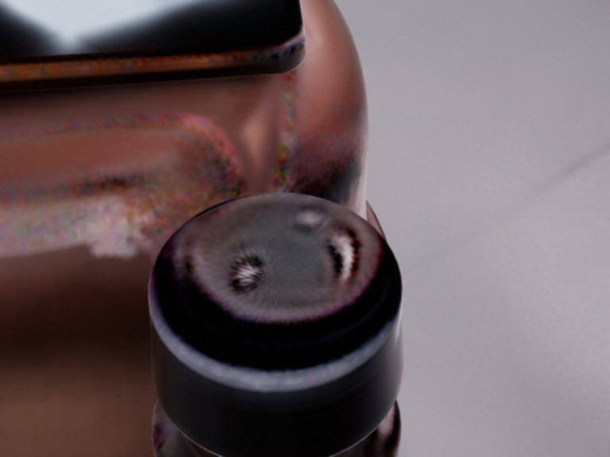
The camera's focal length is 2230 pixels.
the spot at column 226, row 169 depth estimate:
62.6 centimetres
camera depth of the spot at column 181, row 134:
62.3 centimetres
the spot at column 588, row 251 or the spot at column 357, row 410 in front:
the spot at column 357, row 410
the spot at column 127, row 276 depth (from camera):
61.3 centimetres
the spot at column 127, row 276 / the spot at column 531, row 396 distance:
23.9 centimetres
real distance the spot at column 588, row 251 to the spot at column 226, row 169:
26.4 centimetres
